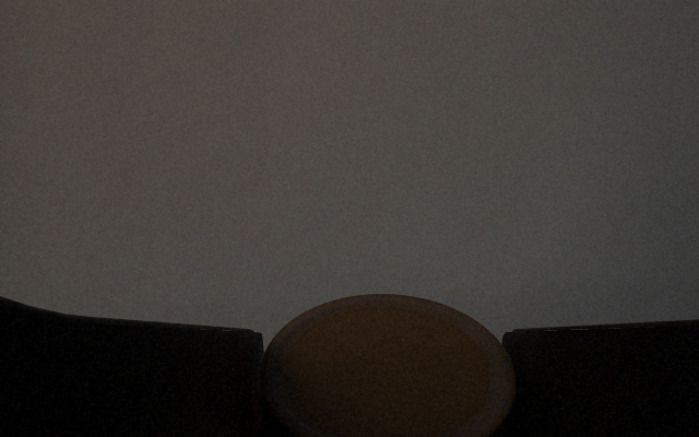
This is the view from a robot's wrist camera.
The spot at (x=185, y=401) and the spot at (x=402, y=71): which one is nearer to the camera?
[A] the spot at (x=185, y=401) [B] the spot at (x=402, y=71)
A
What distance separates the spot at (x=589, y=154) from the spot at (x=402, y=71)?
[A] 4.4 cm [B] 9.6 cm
B
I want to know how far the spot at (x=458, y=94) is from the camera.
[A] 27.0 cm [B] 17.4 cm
A
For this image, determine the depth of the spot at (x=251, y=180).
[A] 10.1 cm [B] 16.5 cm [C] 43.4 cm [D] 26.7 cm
D
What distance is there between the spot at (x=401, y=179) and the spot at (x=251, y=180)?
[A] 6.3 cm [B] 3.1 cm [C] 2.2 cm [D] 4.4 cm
A
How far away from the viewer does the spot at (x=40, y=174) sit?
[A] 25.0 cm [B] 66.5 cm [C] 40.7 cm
A
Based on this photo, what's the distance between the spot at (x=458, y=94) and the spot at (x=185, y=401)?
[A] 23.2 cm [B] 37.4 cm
A
